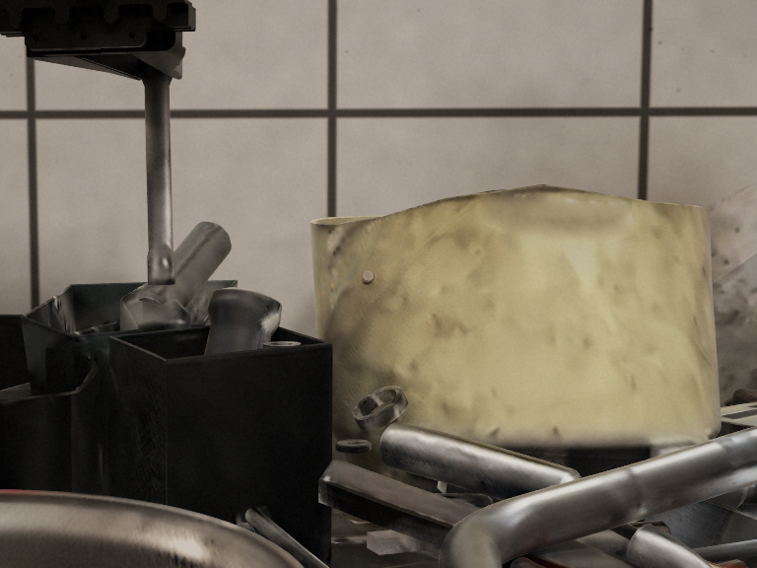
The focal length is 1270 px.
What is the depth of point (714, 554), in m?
0.532
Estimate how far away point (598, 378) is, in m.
0.606
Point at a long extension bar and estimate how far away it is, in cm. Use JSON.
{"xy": [157, 267], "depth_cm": 58.7}
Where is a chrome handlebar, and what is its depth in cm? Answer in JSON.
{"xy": [617, 488], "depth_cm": 49.3}
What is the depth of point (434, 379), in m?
0.616
